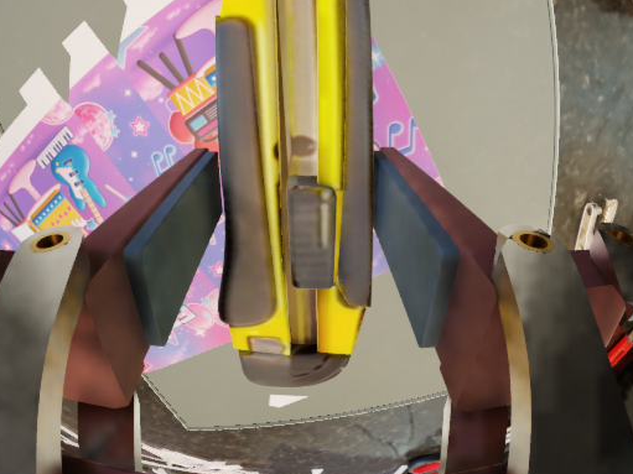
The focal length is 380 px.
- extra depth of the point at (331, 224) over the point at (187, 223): 2.0 cm
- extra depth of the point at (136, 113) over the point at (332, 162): 6.5 cm
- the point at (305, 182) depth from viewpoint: 9.3 cm
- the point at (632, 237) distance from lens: 4.3 cm
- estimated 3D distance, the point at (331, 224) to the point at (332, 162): 1.6 cm
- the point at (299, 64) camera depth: 8.1 cm
